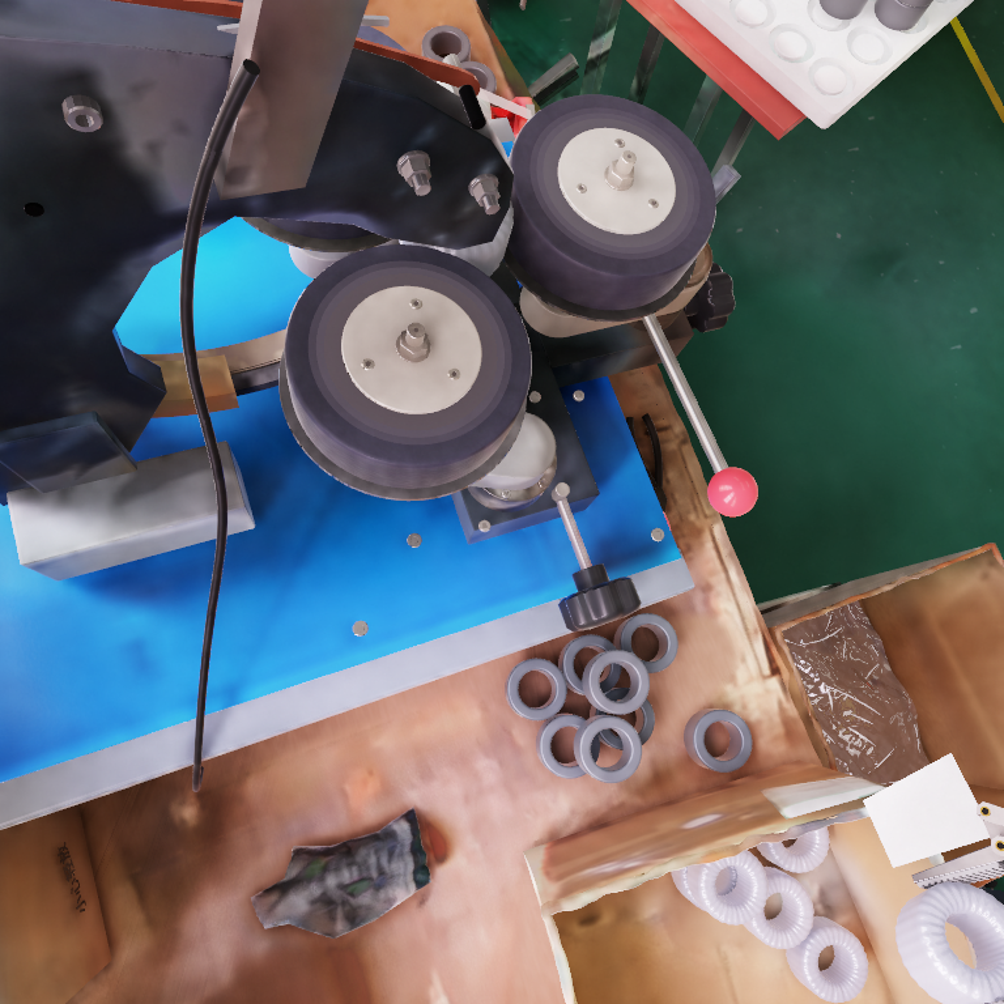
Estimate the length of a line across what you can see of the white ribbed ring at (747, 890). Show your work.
Actual size ≈ 6.6 cm
Edge pixels: (696, 900), (767, 880)
Size in pixels = √((767 - 696)² + (900 - 880)²) = 74 px
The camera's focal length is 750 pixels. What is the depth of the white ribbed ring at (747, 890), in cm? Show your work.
Distance from the camera = focal length · actual size / size in pixels = 750 · 6.6 / 74 = 66.9 cm
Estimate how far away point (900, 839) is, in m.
0.60
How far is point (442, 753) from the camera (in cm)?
76.5
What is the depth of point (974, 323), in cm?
177.2
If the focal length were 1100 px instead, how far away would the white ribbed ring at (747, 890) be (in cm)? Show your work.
Distance from the camera = focal length · actual size / size in pixels = 1100 · 6.6 / 74 = 98.1 cm
